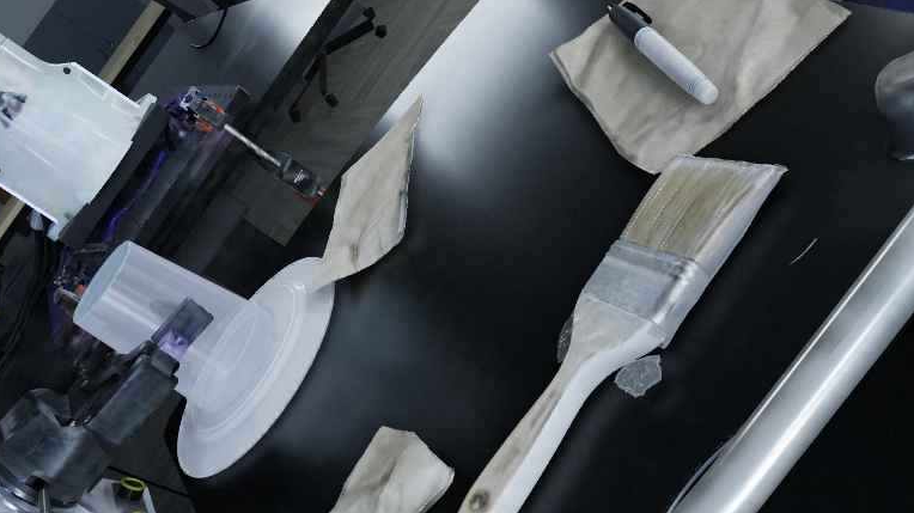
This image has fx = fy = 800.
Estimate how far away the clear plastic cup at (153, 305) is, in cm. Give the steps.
Real size ≈ 13.2 cm
Opposite edges: (99, 269), (255, 372)
Size in pixels = √((255 − 99)² + (372 − 269)²) = 187 px
Depth = focal length × real size ÷ size in pixels = 800 × 13.2 ÷ 187 = 56.5 cm
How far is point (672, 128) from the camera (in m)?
0.383
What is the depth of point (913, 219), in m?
0.164
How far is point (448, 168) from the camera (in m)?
0.551
